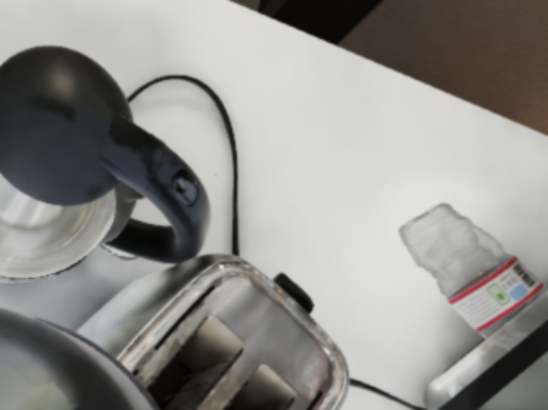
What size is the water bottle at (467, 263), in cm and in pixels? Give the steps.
Physical size ≈ 13.9 cm
Opposite edges: (418, 215), (533, 329)
Apparent size = √((533 - 418)² + (329 - 215)²) = 162 px
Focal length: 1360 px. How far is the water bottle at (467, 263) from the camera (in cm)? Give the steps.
Distance = focal length · physical size / apparent size = 1360 · 13.9 / 162 = 116.7 cm
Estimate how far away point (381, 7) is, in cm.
218.6
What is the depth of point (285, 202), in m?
1.20
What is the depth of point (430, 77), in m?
2.17
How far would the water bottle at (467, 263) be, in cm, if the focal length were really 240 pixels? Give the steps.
Distance = focal length · physical size / apparent size = 240 · 13.9 / 162 = 20.6 cm
